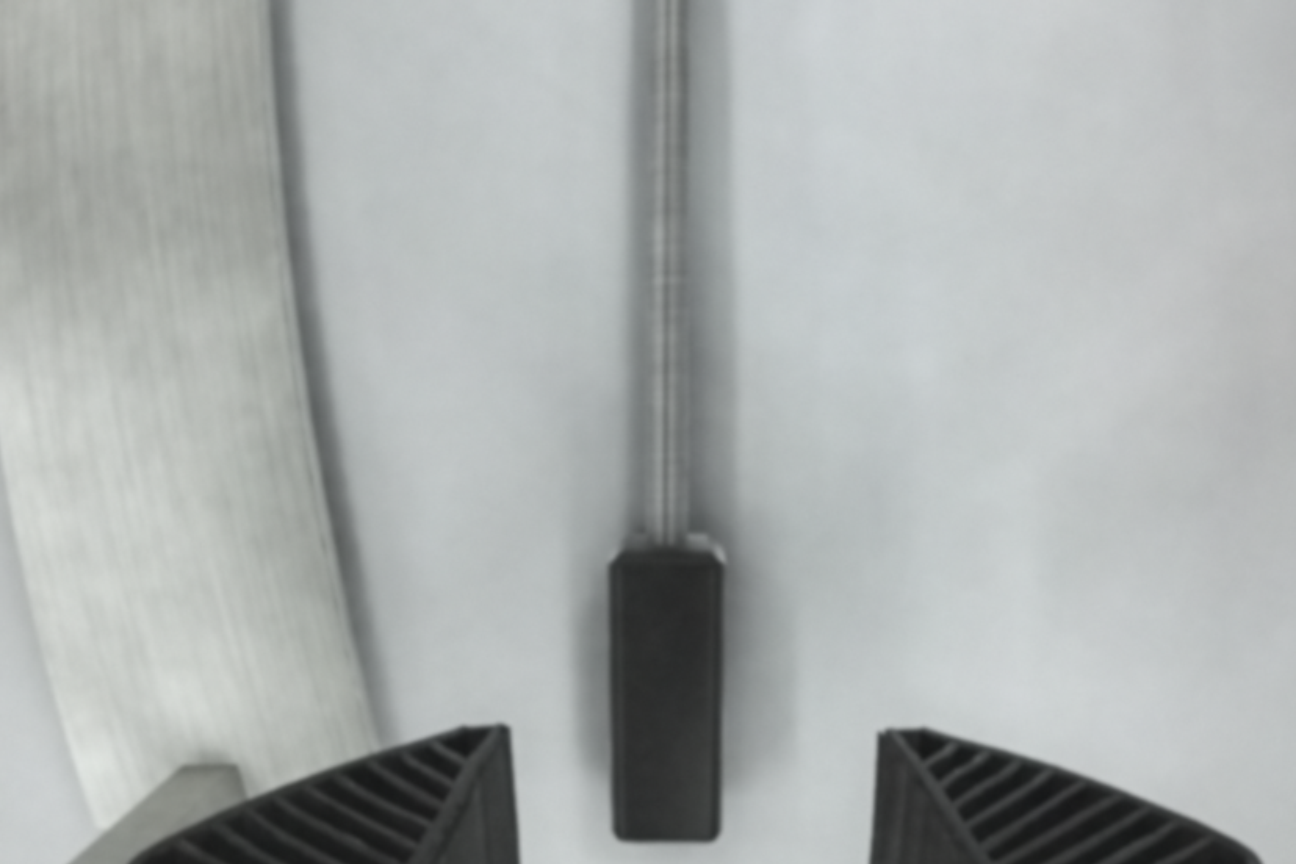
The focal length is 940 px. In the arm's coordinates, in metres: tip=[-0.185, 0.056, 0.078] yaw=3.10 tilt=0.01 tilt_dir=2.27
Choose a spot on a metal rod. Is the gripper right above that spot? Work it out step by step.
Metal rod: pixel (676, 586)
Where the gripper would land: (693, 733)
Error right in the picture ≈ -0.002 m
Error up in the picture ≈ 0.022 m
Picture right, in the arm's axes = (cos(yaw), sin(yaw)) = (cos(3.10), sin(3.10)) = (-0.999, 0.042)
Picture up, in the arm's axes = (-sin(yaw), cos(yaw)) = (-0.042, -0.999)
Move = error right × picture right + error up × picture up = -0.002 × (-0.999, 0.042) + 0.022 × (-0.042, -0.999) = (0.001, -0.022) m
New position = tip + move = (-0.185, 0.056) + (0.001, -0.022) = (-0.184, 0.034) m
Length of the move = √(0.001² + (-0.022)²) = 0.022 m
Lined up (within 0.02 m)? 0.022 ≥ 0.02, so no
